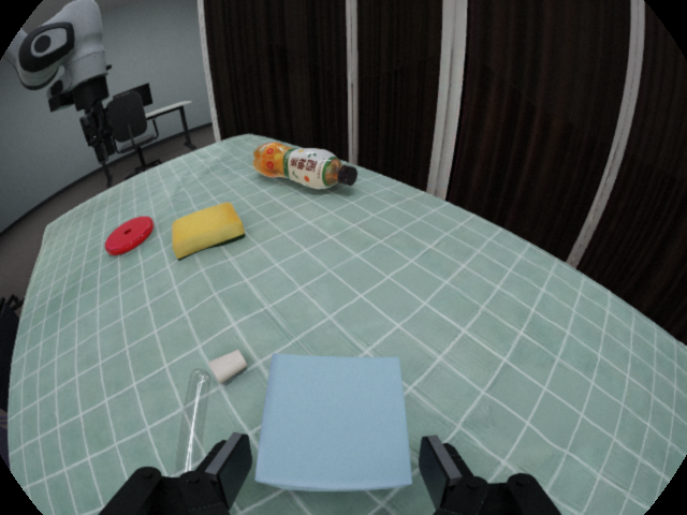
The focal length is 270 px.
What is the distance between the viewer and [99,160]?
343mm

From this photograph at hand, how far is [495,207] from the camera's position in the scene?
59.3 cm

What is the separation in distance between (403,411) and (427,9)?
69.5 centimetres

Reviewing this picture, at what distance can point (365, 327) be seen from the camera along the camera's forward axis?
232mm

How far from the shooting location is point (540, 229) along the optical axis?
2.012ft

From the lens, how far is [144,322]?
0.231 meters

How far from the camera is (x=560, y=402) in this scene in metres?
0.154

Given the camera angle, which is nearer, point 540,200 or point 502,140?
point 502,140

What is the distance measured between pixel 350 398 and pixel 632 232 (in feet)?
2.476

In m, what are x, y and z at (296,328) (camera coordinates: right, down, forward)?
(-0.041, 0.063, 0.231)

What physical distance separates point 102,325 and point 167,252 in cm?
13.6

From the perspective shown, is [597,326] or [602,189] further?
[602,189]

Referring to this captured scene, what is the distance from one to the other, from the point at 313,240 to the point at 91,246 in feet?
1.389

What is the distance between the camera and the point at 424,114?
0.555 m

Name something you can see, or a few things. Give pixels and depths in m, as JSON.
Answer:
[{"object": "orange drink bottle", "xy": [292, 160], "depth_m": 0.415}, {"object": "red round disc", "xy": [145, 225], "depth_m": 0.359}, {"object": "yellow sponge", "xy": [195, 236], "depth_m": 0.300}, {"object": "small pale pink cylinder", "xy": [224, 367], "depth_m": 0.183}, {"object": "clear tube", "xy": [192, 438], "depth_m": 0.136}, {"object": "light blue cube", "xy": [320, 446], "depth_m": 0.098}]

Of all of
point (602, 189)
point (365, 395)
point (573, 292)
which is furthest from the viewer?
point (602, 189)

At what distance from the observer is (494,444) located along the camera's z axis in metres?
0.142

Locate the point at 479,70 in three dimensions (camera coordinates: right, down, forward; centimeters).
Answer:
(26.7, -36.9, 40.2)
